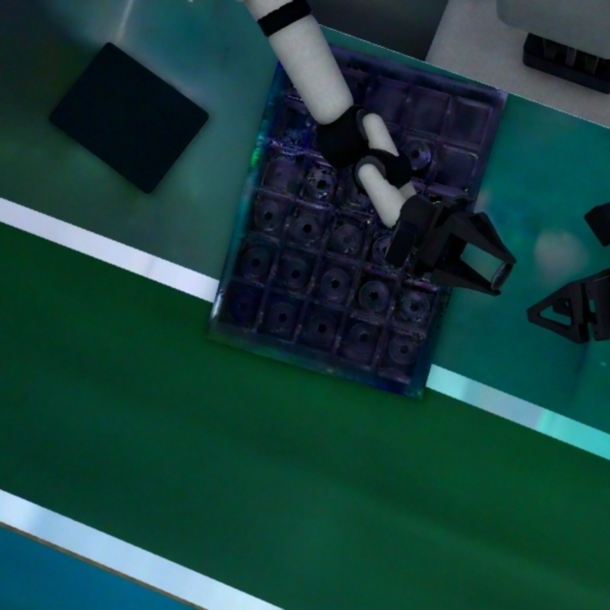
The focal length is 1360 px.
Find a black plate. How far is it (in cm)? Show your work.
Position in the image: (105, 104)
Edge pixels: (78, 79), (179, 155)
Apparent size = √((179 - 78)² + (155 - 79)²) = 126 px
Real size ≈ 17.8 cm
Depth = focal length · real size / apparent size = 1360 · 17.8 / 126 = 192.1 cm
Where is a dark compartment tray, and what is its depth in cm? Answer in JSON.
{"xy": [284, 174], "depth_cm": 181.0}
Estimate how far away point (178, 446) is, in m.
1.784
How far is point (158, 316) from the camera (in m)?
1.807
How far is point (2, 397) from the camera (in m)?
1.813
